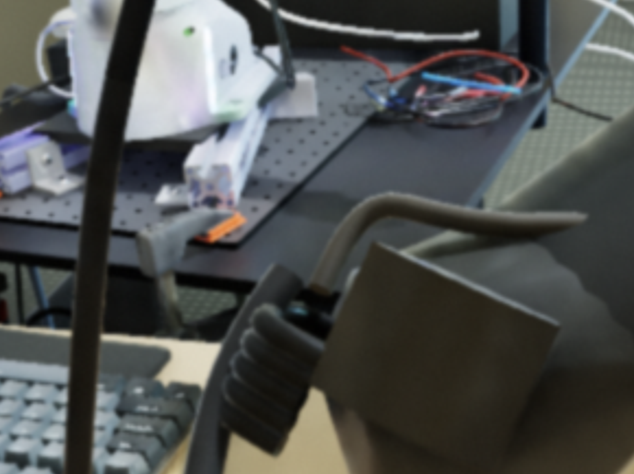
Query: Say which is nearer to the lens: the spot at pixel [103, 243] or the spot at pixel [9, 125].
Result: spot at pixel [103, 243]
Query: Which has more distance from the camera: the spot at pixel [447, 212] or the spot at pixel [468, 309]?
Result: spot at pixel [447, 212]
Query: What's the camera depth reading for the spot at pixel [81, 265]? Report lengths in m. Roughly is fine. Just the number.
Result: 0.24
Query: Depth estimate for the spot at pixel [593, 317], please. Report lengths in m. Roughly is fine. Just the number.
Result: 0.16
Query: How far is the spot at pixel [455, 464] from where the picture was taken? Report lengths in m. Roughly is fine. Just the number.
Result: 0.16
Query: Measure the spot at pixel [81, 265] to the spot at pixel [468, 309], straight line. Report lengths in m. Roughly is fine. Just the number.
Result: 0.12
